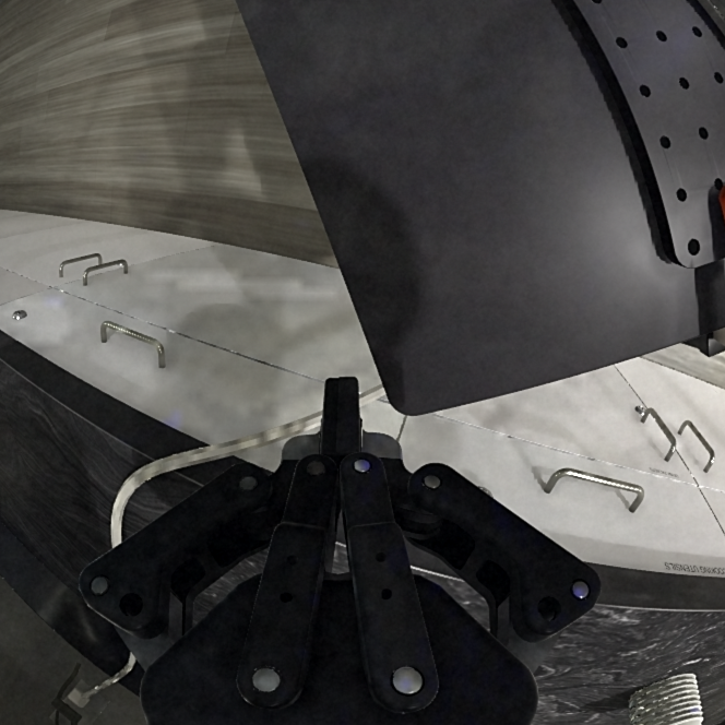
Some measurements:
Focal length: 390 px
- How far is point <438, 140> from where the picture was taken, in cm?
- 16.0 cm
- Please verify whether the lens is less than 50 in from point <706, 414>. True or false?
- true
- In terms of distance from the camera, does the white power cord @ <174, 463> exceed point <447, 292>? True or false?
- true
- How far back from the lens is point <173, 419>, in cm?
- 30.9 cm
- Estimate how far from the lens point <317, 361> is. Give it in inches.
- 18.3 in
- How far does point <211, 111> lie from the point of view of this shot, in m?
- 0.921 m
